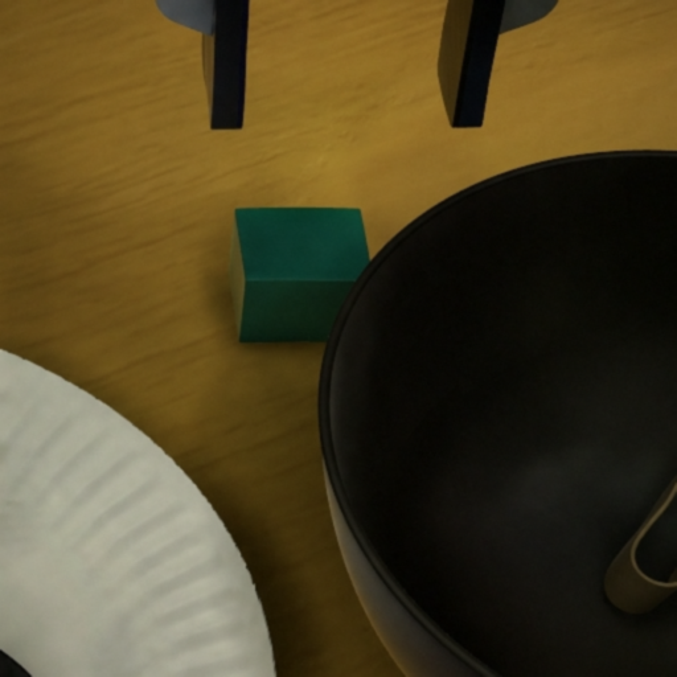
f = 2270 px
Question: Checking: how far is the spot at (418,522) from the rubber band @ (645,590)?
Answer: About 5.3 centimetres

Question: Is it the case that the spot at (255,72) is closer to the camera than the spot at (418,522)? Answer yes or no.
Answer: No

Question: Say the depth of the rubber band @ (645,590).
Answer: About 50.4 centimetres

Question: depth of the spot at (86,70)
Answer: About 63.9 centimetres

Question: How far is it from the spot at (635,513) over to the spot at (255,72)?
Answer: About 18.7 centimetres

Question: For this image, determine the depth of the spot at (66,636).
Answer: About 49.6 centimetres

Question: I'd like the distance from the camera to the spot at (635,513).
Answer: About 53.2 centimetres

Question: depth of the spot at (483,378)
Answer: About 53.5 centimetres

